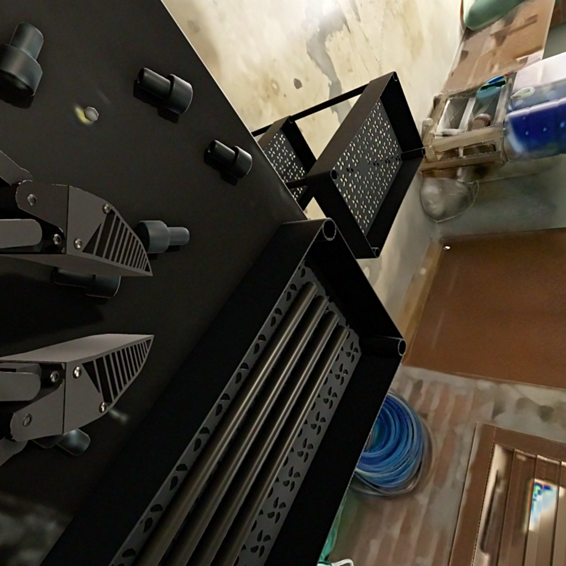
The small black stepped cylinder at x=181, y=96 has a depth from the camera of 24.0 cm.
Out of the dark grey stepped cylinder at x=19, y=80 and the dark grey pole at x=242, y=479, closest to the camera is the dark grey stepped cylinder.
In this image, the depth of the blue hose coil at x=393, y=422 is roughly 164.1 cm.
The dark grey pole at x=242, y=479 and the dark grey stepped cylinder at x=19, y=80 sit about 29.3 cm from each other.
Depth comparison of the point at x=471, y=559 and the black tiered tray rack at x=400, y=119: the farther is the point at x=471, y=559.
